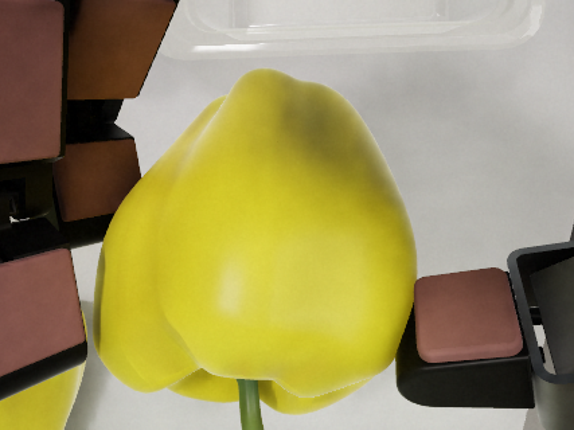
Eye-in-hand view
lens-to-yellow pepper @ (192, 266) distance = 10.3 centimetres
point (527, 378)-to-point (109, 414) depth gap = 17.8 centimetres
point (166, 239) or point (567, 133) farther away = Point (567, 133)
point (336, 196) compared to point (105, 391), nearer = Point (336, 196)
the yellow pepper @ (192, 266) to point (567, 133) straight line = 24.5 centimetres
sensor-to-point (434, 125) distance = 28.2 centimetres
est. distance point (434, 125) to point (109, 414) = 23.0 centimetres
